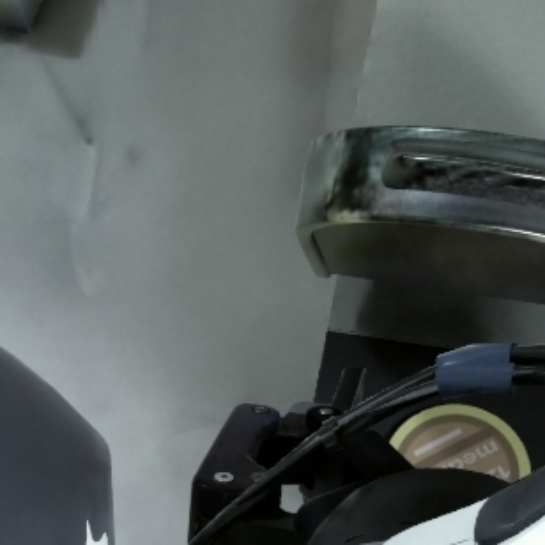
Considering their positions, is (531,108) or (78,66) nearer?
(531,108)

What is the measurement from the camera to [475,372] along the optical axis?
17.32 inches

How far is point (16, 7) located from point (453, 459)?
1.595 ft

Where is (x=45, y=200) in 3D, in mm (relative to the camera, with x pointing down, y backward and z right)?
(-39, -1002, -123)

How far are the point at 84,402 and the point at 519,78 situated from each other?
0.362 metres

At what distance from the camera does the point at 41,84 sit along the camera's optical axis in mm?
1033

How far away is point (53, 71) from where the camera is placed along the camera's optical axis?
1036 mm

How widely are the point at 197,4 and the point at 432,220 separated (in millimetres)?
564

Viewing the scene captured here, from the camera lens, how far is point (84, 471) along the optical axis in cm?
29.9

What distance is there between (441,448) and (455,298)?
57 millimetres

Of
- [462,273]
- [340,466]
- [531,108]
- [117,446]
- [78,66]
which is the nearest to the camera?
[340,466]

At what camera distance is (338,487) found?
51.8 centimetres

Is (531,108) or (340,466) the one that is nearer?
(340,466)

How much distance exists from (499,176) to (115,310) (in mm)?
497

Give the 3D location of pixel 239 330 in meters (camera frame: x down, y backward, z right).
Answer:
(0.030, -0.963, -0.017)

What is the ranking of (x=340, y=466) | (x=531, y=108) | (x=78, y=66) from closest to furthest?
1. (x=340, y=466)
2. (x=531, y=108)
3. (x=78, y=66)

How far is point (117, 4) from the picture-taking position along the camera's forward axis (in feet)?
3.452

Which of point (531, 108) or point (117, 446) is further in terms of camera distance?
point (117, 446)

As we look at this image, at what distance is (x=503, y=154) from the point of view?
0.507m

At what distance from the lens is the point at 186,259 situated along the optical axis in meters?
0.982

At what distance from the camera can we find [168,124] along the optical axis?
3.337 feet

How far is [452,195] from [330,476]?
0.086 meters

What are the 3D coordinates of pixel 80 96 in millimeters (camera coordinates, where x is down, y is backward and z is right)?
(-97, -1028, -106)
